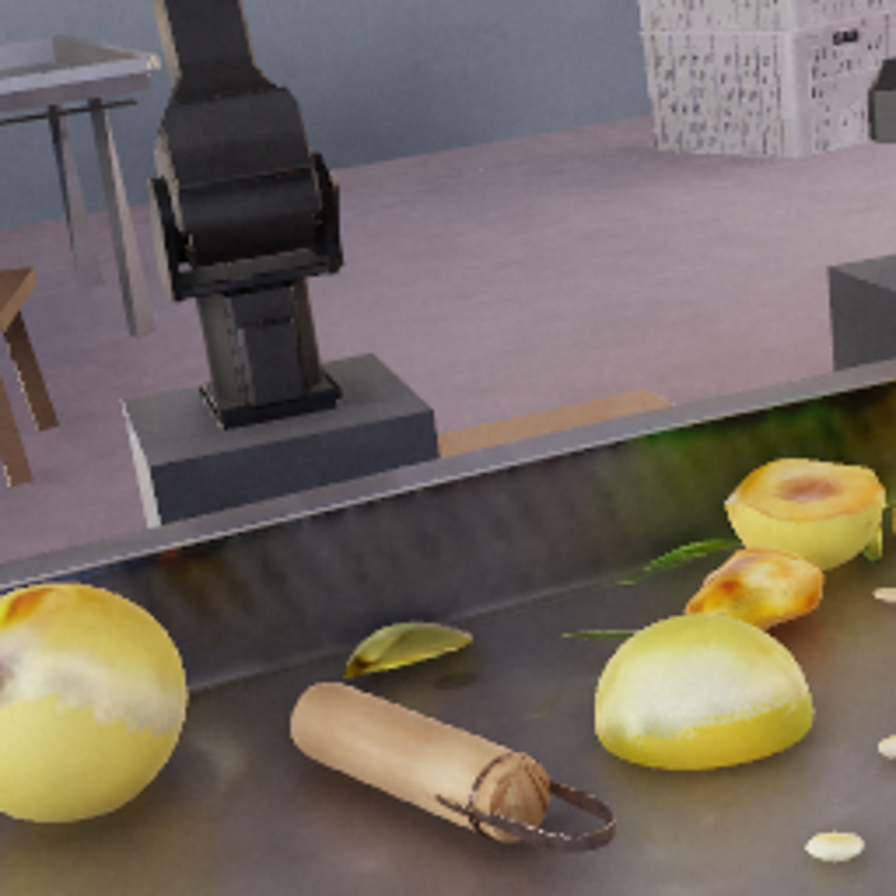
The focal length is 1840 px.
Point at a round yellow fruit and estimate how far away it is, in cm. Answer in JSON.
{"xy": [26, 684], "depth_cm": 49.9}
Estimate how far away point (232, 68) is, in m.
0.880
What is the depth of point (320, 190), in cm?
89.1
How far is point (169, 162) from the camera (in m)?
0.864
